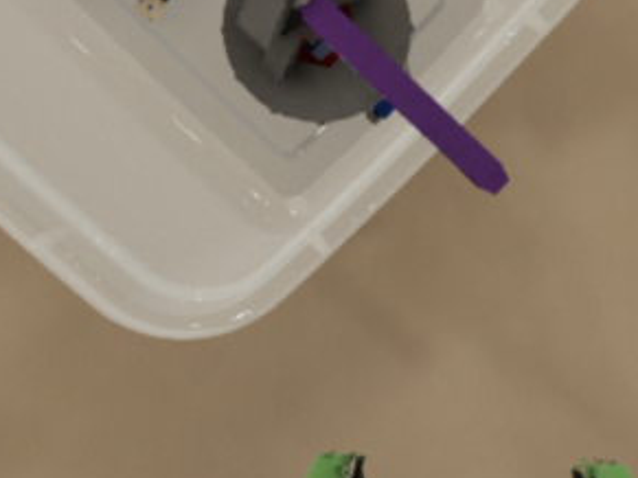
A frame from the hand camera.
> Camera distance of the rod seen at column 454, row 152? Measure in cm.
I'd estimate 15.9 cm.
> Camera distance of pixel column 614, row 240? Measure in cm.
I'd estimate 26.9 cm.
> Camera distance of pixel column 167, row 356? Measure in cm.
I'd estimate 32.7 cm.
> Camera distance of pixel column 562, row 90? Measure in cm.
I'd estimate 26.9 cm.
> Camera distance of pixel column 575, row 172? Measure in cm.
I'd estimate 27.1 cm.
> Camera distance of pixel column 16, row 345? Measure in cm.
I'd estimate 34.5 cm.
